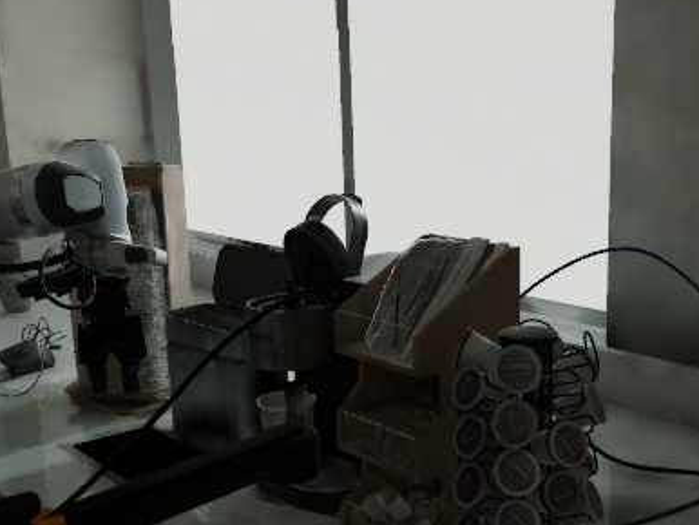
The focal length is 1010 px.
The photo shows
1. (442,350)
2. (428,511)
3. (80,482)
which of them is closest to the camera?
(442,350)

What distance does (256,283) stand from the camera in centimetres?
179.3

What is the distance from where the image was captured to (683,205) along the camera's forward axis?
5.727ft

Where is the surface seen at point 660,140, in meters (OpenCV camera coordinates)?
(0.534, -0.209, 1.766)

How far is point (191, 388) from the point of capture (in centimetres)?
176.1

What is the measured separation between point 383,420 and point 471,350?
24.8cm

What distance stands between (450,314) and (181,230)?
90.3cm

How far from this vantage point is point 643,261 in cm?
182.5

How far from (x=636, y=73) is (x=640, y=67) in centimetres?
1.1

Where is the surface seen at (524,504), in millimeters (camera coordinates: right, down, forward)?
(189, 261, 1084)

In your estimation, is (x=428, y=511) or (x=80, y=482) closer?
(x=428, y=511)

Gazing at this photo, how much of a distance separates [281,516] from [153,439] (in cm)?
50.8

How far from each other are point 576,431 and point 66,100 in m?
2.45

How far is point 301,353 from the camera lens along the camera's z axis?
1.48m

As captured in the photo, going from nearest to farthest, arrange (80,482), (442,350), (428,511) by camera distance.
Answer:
1. (442,350)
2. (428,511)
3. (80,482)

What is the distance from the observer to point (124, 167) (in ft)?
6.48

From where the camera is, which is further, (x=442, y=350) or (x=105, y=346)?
(x=105, y=346)

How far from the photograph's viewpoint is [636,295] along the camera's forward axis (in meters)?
1.85

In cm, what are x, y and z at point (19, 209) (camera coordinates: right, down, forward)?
(-41.8, -6.7, 128.6)

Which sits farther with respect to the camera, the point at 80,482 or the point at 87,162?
the point at 80,482

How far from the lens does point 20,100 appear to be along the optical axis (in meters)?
3.06

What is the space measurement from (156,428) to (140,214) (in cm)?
39.9

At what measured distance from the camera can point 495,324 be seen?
50.17 inches
